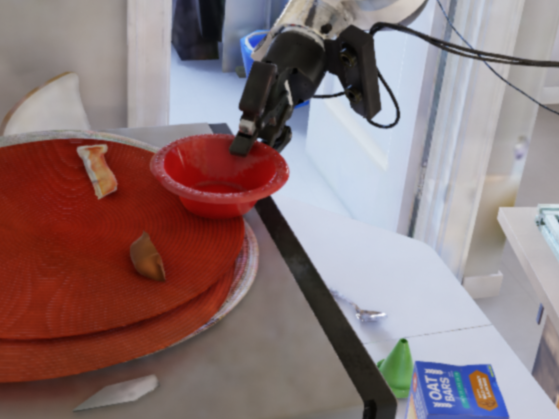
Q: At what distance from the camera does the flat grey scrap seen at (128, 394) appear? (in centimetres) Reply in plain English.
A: The flat grey scrap seen at (128, 394) has a depth from the camera of 78.2 cm.
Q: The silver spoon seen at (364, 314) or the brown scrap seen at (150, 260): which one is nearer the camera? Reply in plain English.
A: From the camera's viewpoint, the closer of the silver spoon seen at (364, 314) and the brown scrap seen at (150, 260) is the brown scrap.
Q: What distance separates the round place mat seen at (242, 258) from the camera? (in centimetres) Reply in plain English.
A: Along the camera's viewing axis, the round place mat seen at (242, 258) is 95.3 cm out.
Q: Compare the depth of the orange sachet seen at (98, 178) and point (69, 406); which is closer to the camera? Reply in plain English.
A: Between the orange sachet seen at (98, 178) and point (69, 406), the one more in the foreground is point (69, 406).
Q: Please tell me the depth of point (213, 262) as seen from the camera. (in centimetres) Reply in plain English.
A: From the lens, point (213, 262) is about 92.7 cm away.
